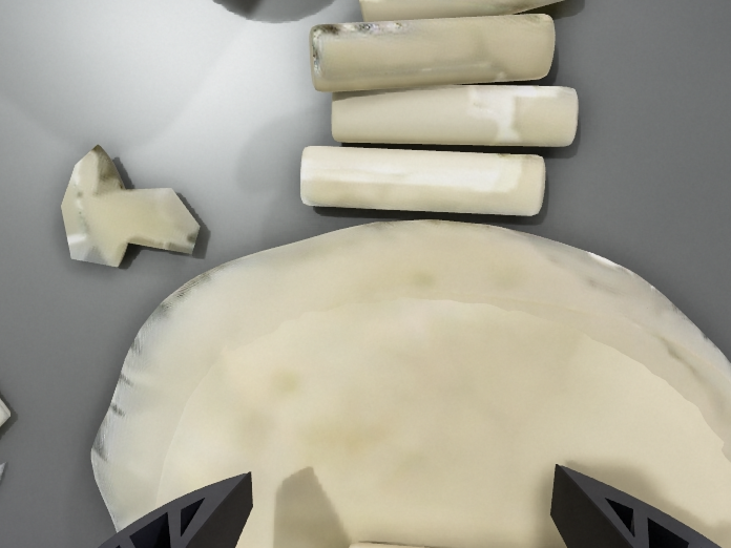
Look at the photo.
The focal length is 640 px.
From the lens, the cream angular scrap at column 122, row 217 is about 22.3 centimeters away.
Taking depth into account, the surface at column 251, row 181 and the cream angular scrap at column 122, row 217 are 4.6 centimeters apart.
The depth of the cream cylinder at column 417, row 50 is 19.9 centimeters.
The direct distance between the cream cylinder at column 417, row 50 and the surface at column 255, row 130 works out to 6.5 centimeters.
The range from the camera to the surface at column 147, row 44 is 22.6 centimeters.
